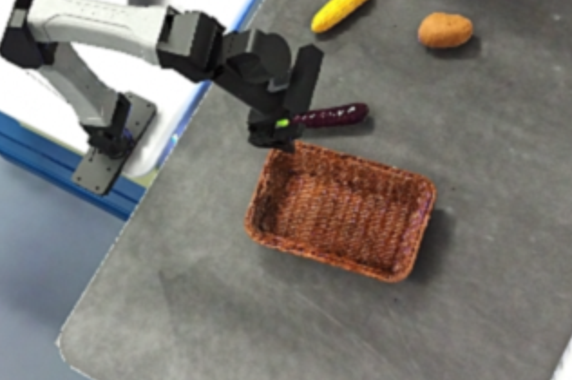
The z-distance from the camera to the yellow corn cob at (328, 17) is 5ft.
The span of the brown woven basket at (272, 227) along its longest direction is 1ft.
